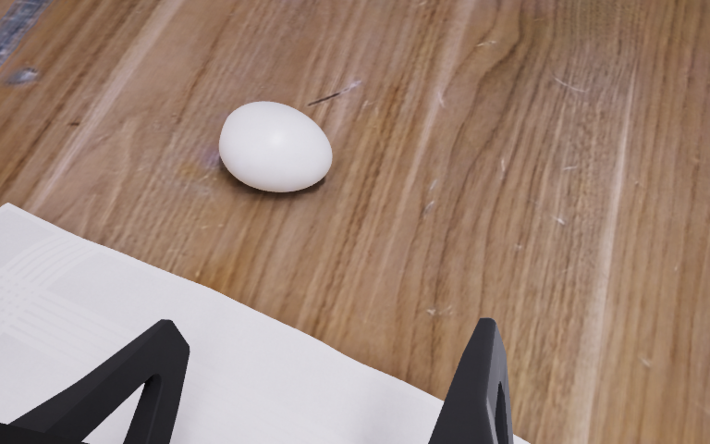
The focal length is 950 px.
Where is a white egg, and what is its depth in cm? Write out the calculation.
Location: (295, 159)
Opposite edges: (219, 147), (330, 147)
Apparent size = 330 - 219 = 111 px
Real size ≈ 5.5 cm
Distance = focal length × real size / apparent size = 950 × 5.5 / 111 = 47.1 cm
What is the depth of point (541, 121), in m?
0.540
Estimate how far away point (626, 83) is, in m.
0.567
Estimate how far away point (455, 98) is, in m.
0.549
